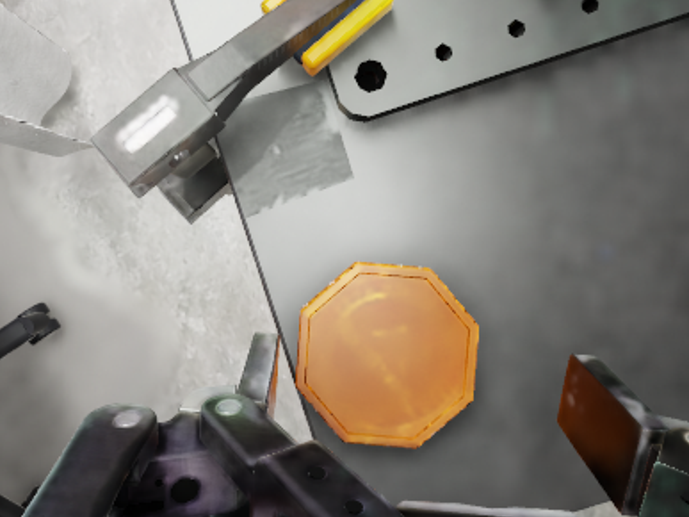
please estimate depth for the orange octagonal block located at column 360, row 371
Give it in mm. 212 mm.
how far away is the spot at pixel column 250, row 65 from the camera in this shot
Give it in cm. Somewhere near 16.5 cm.
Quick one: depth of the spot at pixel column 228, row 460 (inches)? 4.1 in or so.
